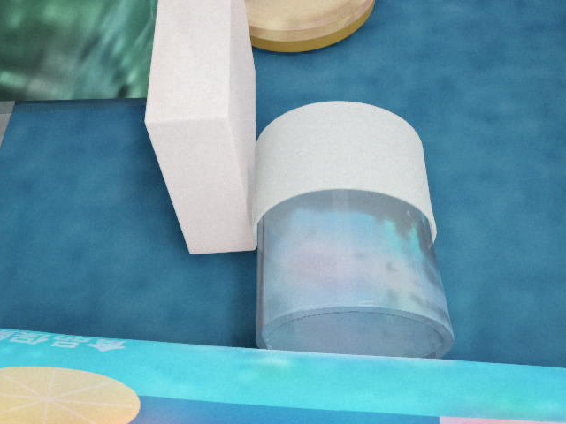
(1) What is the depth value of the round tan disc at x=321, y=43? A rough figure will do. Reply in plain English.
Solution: 32 cm.
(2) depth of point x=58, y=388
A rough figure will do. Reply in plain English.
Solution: Its depth is about 19 cm.
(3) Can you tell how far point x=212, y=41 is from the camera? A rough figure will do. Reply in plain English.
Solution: It's about 23 cm away.
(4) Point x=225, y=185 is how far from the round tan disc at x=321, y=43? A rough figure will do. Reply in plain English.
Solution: Around 11 cm, point to point.
